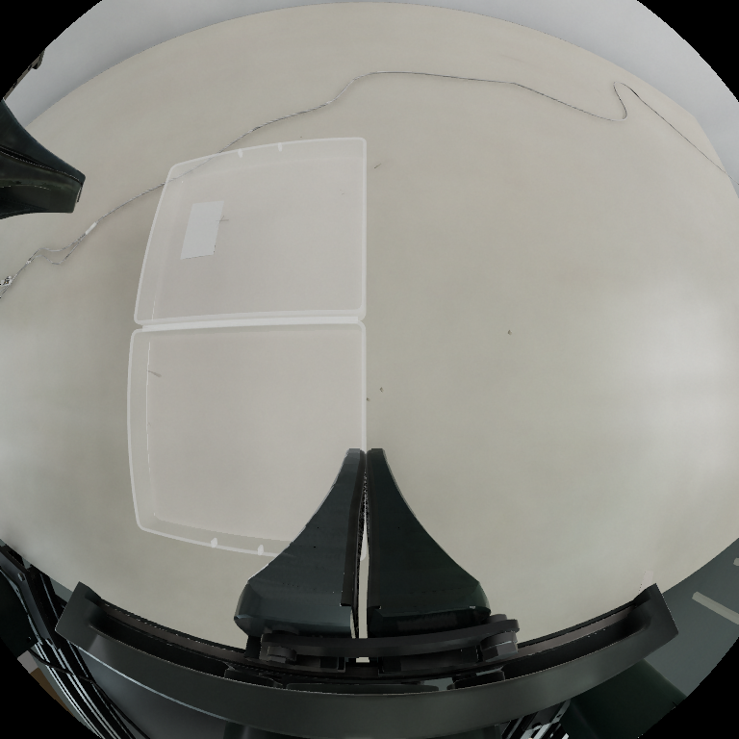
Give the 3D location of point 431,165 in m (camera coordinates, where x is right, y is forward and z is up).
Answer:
(0.041, 0.177, 0.137)

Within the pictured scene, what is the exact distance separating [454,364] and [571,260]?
11.4 centimetres

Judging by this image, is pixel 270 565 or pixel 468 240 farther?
pixel 468 240

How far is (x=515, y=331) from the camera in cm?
16.8

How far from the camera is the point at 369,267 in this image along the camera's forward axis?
17.0 cm

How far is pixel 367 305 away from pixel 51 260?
0.30 meters

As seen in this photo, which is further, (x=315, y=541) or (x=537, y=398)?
(x=537, y=398)

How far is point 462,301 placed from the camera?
0.555 ft

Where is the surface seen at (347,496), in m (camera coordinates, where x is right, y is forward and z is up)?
(-0.006, 0.085, -0.036)

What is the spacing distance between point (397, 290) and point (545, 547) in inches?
7.35

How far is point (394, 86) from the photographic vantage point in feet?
0.60

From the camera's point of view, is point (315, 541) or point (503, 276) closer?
point (315, 541)

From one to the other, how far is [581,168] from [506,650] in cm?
29.9

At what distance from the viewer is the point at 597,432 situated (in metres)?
0.16

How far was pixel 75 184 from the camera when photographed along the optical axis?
7.5 cm

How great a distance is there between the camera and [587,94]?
191 millimetres

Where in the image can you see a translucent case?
(285,303)

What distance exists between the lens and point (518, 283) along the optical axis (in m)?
0.17
